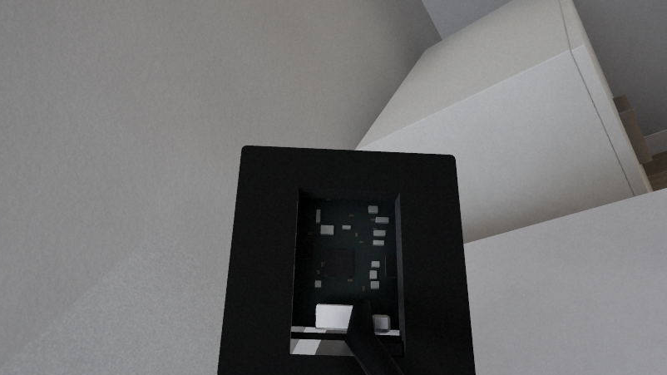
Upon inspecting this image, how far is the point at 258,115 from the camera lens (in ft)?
2.504

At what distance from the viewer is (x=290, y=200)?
0.306 feet

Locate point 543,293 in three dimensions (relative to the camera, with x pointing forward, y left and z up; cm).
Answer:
(46.6, -21.7, -11.0)

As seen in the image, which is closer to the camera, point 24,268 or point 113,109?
point 24,268

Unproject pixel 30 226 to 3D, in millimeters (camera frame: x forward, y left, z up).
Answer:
(426, 295, -38)

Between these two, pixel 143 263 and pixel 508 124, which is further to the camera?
pixel 508 124

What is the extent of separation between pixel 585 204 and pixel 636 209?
0.347 metres

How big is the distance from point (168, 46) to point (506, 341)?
0.584 m

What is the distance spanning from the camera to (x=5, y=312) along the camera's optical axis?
0.386 m

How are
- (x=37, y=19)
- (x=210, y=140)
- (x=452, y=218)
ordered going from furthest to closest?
(x=210, y=140)
(x=37, y=19)
(x=452, y=218)

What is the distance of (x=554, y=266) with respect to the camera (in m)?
0.492

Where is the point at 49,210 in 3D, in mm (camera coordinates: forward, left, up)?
(445, 288, -24)

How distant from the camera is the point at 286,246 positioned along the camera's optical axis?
0.293 feet

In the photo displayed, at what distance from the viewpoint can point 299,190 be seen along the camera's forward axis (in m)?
0.096

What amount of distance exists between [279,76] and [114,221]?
1.503 ft

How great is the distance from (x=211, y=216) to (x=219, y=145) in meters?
0.119

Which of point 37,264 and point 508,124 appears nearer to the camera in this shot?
point 37,264

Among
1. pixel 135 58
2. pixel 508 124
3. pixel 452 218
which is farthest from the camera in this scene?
pixel 508 124

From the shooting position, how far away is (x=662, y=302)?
38.4 cm

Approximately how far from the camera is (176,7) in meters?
0.695

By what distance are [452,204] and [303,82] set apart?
0.849 m

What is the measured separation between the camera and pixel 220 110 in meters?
0.695

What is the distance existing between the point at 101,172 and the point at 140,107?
11.4 centimetres
